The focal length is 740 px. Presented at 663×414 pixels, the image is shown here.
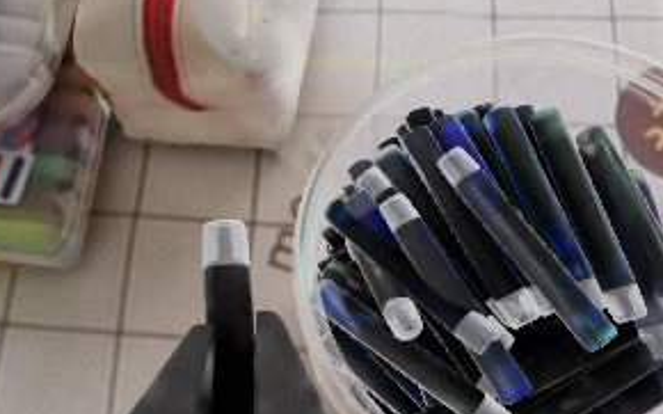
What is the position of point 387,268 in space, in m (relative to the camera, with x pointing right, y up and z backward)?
(0.013, -0.014, -0.182)

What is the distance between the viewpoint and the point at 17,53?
0.27 meters

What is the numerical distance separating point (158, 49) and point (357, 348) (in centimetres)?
11.6

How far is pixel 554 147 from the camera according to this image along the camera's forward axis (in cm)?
18.4

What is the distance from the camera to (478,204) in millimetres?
173

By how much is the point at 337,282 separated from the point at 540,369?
0.163 ft

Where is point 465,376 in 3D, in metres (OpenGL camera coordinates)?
(0.030, -0.039, -0.183)

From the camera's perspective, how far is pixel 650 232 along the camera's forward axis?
18.2cm

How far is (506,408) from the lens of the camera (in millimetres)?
178

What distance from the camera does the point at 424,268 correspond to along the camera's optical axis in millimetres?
176

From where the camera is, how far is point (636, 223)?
184mm

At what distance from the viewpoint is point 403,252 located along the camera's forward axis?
0.18m

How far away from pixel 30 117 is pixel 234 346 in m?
0.21
